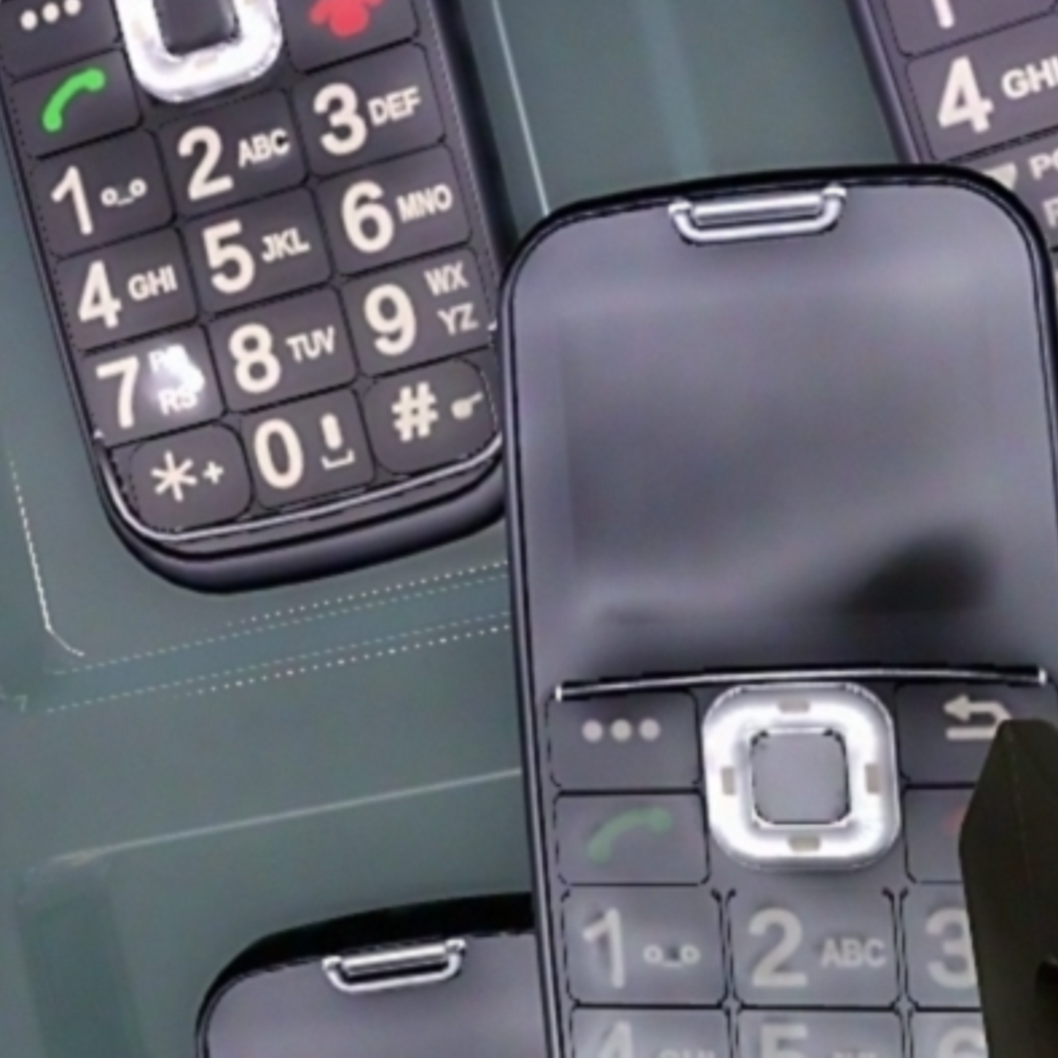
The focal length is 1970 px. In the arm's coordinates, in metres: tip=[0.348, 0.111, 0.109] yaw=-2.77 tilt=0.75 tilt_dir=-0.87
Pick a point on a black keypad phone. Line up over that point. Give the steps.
Black keypad phone: pixel (189, 261)
Where the gripper would land: (603, 649)
Error right in the picture ≈ -0.048 m
Error up in the picture ≈ 0.038 m
Picture right, in the arm's axes = (cos(yaw), sin(yaw)) = (cos(-2.77), sin(-2.77)) = (-0.932, -0.363)
Picture up, in the arm's axes = (-sin(yaw), cos(yaw)) = (0.363, -0.932)
Move = error right · picture right + error up · picture up = -0.048 · (-0.932, -0.363) + 0.038 · (0.363, -0.932) = (0.059, -0.018) m
Target = tip + move = (0.348, 0.111) + (0.059, -0.018) = (0.407, 0.093) m
Length of the move = √(0.059² + (-0.018)²) = 0.062 m
Lined up already (within 0.02 m)? 0.062 ≥ 0.02, so no
